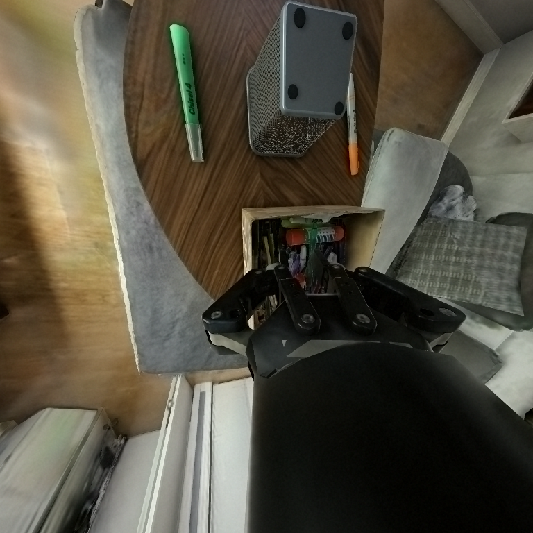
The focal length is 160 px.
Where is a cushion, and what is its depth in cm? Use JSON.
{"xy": [493, 273], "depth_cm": 79.5}
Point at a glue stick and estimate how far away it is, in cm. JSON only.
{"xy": [331, 234], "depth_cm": 26.9}
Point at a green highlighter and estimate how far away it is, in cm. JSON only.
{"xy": [181, 37], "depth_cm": 17.6}
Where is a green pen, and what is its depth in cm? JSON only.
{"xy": [312, 237], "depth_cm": 24.3}
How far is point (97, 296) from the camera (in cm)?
116.0
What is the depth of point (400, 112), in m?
1.208
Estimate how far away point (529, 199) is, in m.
0.956
